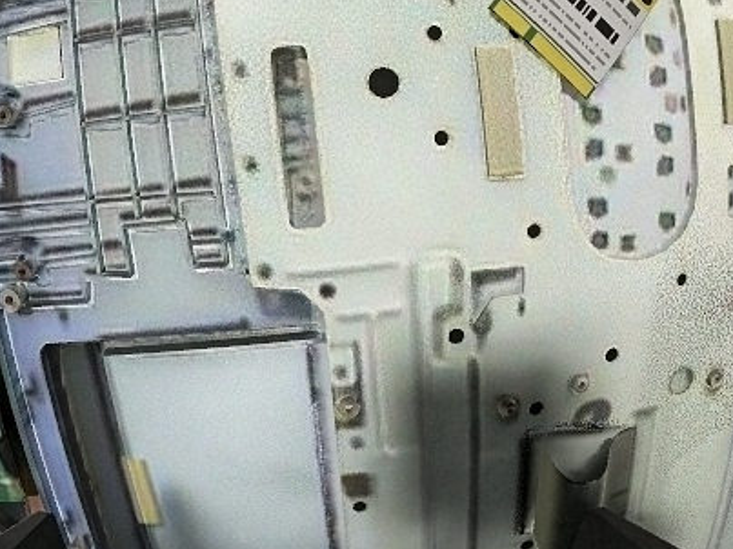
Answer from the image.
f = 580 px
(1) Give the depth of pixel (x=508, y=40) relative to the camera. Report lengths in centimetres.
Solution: About 10.5 centimetres.
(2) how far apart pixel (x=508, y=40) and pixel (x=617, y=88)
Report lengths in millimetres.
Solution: It's about 27 millimetres.
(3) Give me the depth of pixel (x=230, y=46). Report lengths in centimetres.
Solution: I'd estimate 10.0 centimetres.
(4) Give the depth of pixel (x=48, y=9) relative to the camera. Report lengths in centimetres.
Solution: Roughly 9.8 centimetres from the viewpoint.
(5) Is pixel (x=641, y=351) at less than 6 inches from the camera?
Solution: Yep.
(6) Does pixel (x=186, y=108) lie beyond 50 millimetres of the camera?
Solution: Yep.
